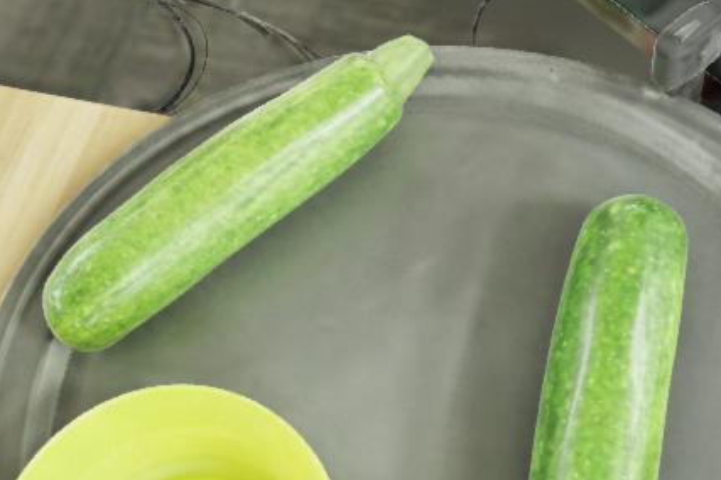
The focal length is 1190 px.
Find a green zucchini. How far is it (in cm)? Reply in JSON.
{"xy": [640, 271], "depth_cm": 41.2}
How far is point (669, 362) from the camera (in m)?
0.404
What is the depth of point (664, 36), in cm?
45.7
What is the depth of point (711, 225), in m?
0.461
